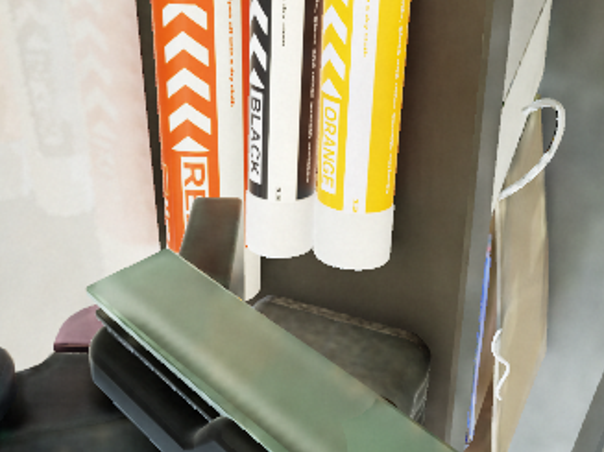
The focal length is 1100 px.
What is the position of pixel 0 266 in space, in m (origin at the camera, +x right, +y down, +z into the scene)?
(-0.056, 0.008, 0.207)

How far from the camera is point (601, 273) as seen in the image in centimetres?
130.8

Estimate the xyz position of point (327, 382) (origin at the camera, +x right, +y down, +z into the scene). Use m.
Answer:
(0.002, 0.013, 0.094)

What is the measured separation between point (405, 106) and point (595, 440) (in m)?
0.098

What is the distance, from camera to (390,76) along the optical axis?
23.3 cm

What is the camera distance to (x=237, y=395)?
0.095m

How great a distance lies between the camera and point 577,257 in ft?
4.288

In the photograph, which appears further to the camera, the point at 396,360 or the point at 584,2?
the point at 584,2

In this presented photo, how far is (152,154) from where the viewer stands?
26.9cm

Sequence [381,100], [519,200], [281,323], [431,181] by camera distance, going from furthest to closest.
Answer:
[519,200]
[281,323]
[431,181]
[381,100]

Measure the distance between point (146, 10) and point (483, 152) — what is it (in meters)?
0.081

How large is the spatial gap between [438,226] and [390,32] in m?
0.057

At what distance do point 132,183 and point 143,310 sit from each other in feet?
0.492

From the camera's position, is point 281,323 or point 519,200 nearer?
point 281,323

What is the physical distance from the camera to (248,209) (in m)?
0.263

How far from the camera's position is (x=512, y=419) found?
4.057 ft

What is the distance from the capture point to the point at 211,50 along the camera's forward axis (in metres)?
0.242

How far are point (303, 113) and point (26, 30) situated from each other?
0.068 m

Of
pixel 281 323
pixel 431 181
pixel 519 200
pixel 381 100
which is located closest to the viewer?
pixel 381 100

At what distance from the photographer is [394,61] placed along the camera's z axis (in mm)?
232

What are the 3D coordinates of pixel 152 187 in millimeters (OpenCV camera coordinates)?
(-36, -9, 266)

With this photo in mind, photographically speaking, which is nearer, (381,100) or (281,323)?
(381,100)

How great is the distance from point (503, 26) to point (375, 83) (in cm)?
2.9
